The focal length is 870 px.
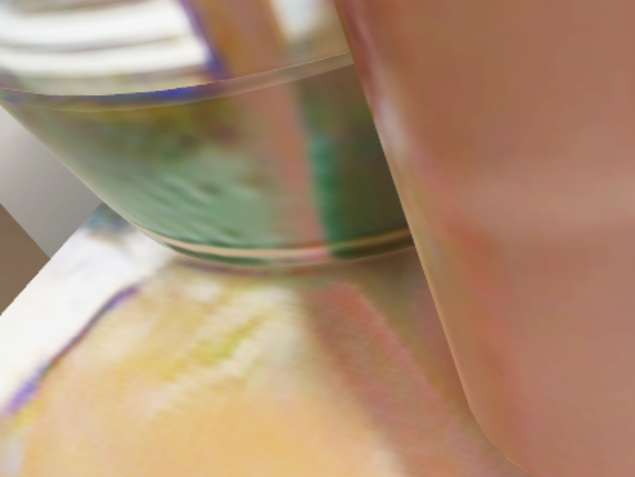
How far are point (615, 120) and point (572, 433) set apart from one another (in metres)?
0.054

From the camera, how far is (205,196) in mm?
200

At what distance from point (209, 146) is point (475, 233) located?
0.287 feet

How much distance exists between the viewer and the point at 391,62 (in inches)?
4.02

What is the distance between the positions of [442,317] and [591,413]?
0.098 ft

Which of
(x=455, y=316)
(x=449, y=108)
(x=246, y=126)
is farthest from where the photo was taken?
(x=246, y=126)

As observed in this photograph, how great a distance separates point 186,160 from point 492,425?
88 millimetres

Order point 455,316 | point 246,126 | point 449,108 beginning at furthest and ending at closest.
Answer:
point 246,126 → point 455,316 → point 449,108

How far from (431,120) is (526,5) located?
2.1 centimetres

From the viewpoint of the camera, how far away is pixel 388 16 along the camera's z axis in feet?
0.319

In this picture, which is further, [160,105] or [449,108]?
[160,105]

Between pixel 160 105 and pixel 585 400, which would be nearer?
pixel 585 400

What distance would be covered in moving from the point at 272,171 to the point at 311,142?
0.49 inches

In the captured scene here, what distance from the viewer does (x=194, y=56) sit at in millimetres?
165

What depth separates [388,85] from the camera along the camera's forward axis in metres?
0.106

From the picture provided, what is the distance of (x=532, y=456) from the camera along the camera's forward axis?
13.5 centimetres

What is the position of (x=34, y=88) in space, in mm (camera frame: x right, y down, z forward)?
(-58, -31, 191)

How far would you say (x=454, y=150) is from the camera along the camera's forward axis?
4.04 inches

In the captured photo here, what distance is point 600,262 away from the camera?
10.2 centimetres

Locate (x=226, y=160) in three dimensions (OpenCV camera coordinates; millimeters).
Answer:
(-19, -16, 187)

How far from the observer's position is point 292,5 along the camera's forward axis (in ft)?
0.507

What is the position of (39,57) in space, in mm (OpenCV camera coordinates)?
(-54, -35, 182)
